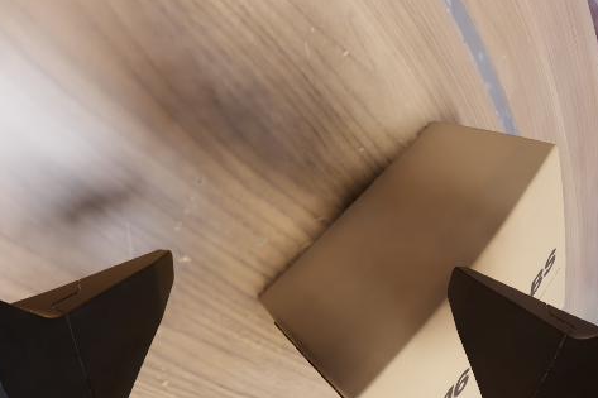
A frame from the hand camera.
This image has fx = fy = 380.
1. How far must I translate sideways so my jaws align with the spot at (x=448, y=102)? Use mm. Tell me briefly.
Should be 93 mm to the right.
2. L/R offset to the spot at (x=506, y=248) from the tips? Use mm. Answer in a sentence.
I'd say 86 mm to the right.
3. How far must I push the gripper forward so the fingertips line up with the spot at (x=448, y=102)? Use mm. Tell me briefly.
The spot at (x=448, y=102): 142 mm.
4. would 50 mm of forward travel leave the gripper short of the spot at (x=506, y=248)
no
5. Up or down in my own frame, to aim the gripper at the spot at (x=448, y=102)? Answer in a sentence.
It's up.
